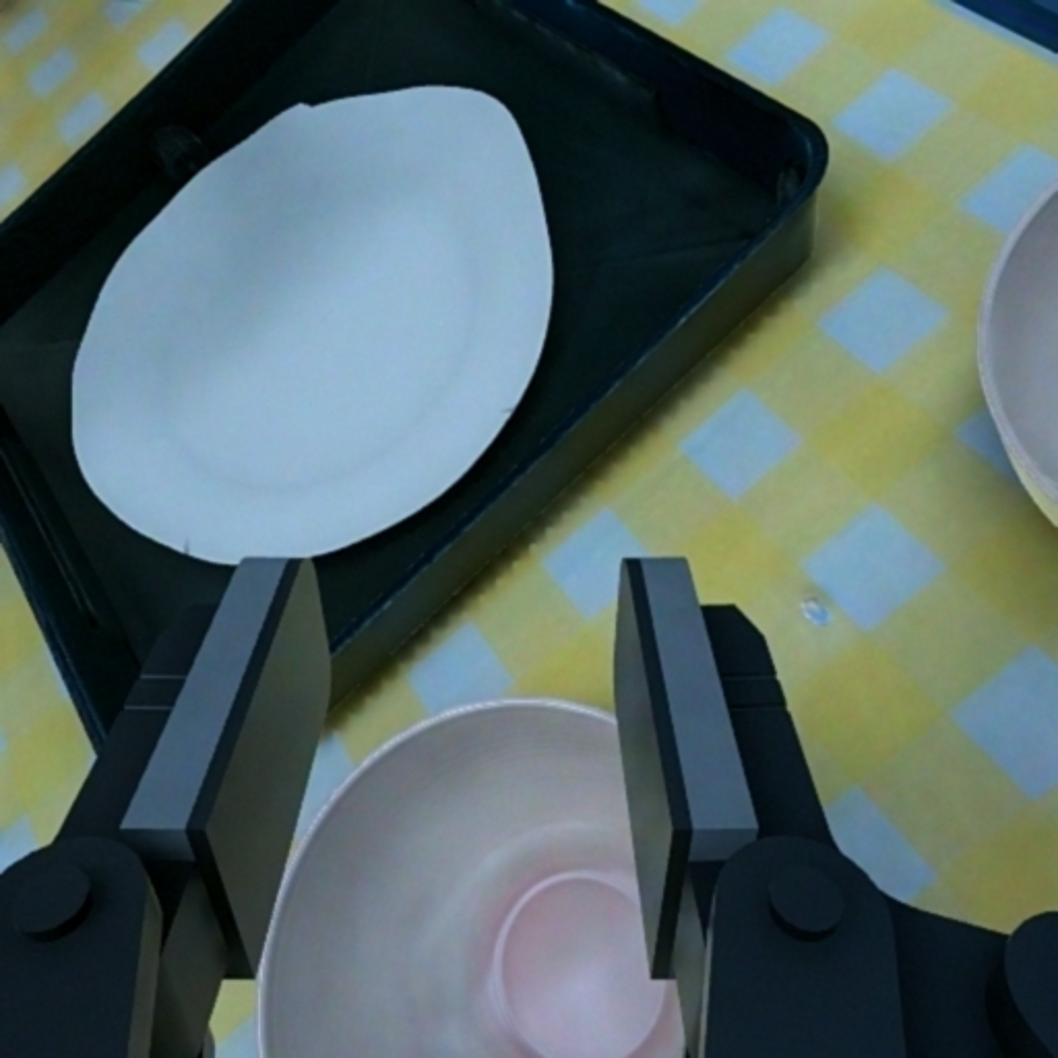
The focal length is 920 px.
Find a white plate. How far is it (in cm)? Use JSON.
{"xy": [397, 261], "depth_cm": 34.1}
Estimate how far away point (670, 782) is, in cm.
7.4
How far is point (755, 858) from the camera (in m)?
0.067
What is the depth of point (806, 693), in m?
0.242
